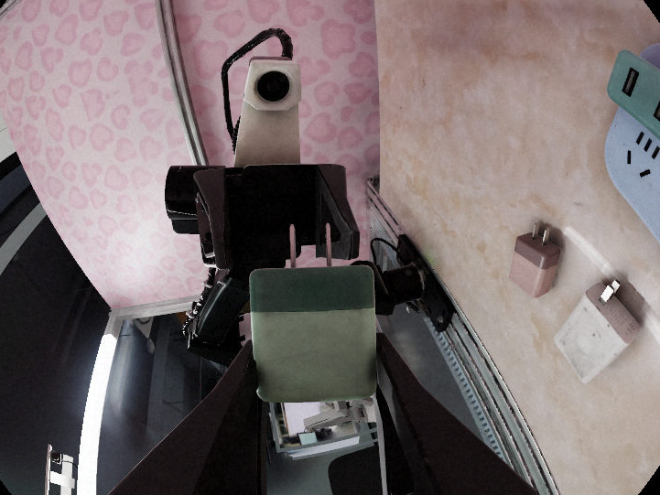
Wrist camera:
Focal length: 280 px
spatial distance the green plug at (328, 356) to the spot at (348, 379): 1.0 cm
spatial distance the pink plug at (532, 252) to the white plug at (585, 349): 9.3 cm
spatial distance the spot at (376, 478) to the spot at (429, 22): 207.6 cm
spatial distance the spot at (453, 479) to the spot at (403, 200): 50.0 cm
